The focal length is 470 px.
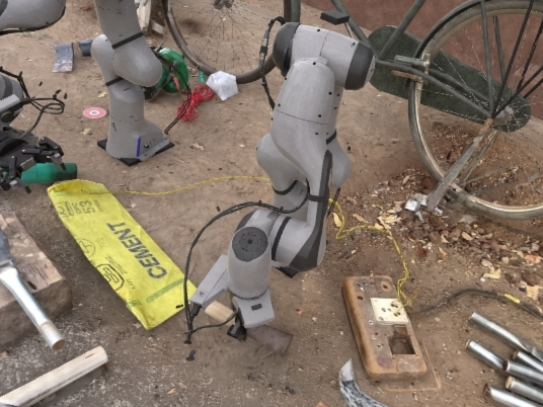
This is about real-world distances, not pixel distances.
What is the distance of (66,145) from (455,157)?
1438mm

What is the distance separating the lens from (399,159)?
179.8cm

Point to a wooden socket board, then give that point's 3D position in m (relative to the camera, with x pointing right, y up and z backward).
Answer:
[391,334], at (0.313, -0.339, -1.202)

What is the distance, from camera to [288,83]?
0.876 m

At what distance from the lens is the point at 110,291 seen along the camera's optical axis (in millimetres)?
1229

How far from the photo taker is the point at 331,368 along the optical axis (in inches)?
45.50

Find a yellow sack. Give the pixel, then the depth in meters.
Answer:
[153, 271], 1.261 meters

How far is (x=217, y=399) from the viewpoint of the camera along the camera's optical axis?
105.1 cm

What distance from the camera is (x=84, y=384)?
1032mm

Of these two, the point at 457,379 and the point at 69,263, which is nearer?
the point at 457,379

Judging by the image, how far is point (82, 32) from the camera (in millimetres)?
2393

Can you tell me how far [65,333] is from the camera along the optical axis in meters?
1.116

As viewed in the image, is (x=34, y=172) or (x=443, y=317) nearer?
(x=443, y=317)

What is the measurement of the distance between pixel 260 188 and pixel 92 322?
27.92 inches

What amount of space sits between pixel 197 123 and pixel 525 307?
136.3 centimetres

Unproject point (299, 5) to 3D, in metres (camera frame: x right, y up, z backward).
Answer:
(0.111, 0.781, -1.791)

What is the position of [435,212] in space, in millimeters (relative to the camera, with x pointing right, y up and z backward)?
(589, -31, -1632)

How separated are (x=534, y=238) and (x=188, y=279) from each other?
46.77 inches
